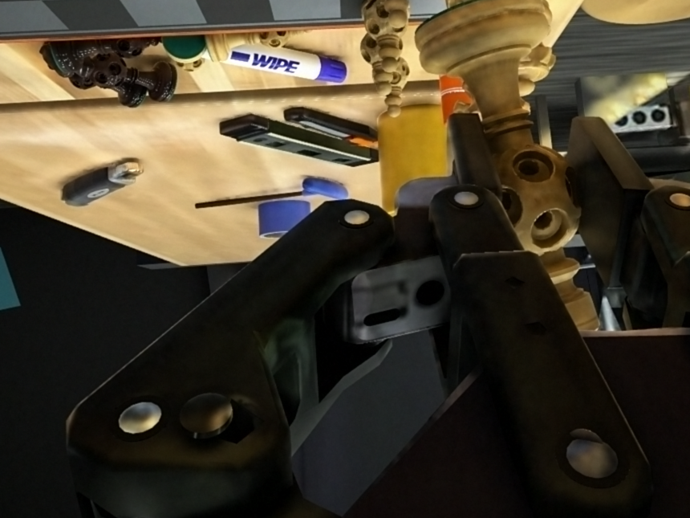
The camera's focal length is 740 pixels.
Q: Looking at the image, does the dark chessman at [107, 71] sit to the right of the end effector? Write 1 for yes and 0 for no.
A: 0
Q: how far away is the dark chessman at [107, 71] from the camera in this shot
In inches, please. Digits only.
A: 20.0
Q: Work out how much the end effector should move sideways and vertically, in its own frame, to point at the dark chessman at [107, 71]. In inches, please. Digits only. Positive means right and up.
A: [-8.7, -3.9]
